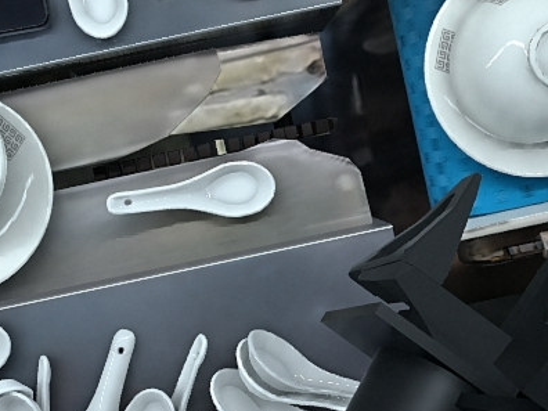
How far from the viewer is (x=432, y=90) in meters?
0.454

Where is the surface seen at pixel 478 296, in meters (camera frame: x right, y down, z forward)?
(0.426, 0.189, 1.381)

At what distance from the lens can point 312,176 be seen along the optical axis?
504 millimetres

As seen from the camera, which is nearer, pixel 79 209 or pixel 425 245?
pixel 425 245

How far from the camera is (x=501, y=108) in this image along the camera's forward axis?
1.436 ft

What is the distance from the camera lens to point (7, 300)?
1.595ft

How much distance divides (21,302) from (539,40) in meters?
0.407

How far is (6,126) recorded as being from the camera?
47.3cm

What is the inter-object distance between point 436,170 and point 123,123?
0.817 feet

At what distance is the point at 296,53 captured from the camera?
507 millimetres

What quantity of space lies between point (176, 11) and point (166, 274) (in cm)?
19.8

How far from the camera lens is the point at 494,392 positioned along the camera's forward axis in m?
0.274

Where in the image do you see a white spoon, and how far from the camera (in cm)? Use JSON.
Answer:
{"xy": [285, 366], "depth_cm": 47.8}

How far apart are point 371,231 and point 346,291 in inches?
1.90

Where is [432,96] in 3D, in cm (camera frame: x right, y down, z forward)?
(11.2, -7.8, 45.4)

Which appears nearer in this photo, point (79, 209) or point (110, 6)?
point (110, 6)

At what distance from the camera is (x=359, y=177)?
0.507m
